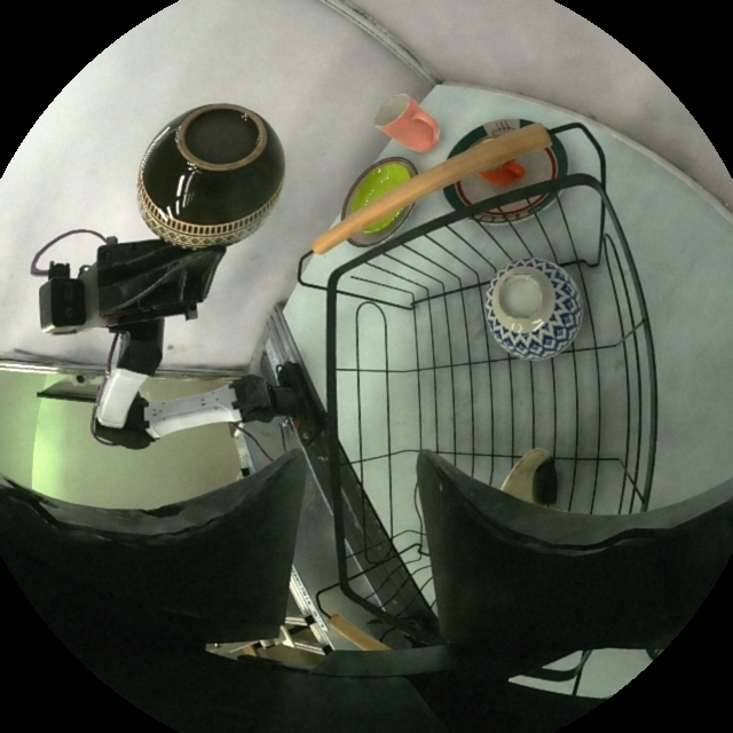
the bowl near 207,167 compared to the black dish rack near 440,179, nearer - the bowl
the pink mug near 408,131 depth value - 35.3 centimetres
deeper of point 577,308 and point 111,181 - point 111,181
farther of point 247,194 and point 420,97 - point 420,97
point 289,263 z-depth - 69.0 centimetres
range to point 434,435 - 39.5 centimetres
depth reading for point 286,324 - 72.5 centimetres
